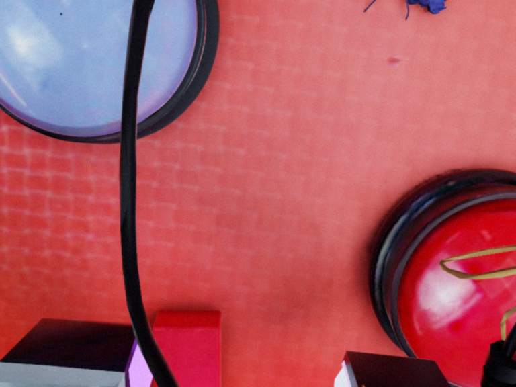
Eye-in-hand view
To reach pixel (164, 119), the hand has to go left.
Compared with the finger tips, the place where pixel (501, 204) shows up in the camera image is higher.
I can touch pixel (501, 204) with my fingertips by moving 0.082m right, 0.037m up and 0.030m forward.
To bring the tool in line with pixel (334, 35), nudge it right.
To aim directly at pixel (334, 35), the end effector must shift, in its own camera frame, up.
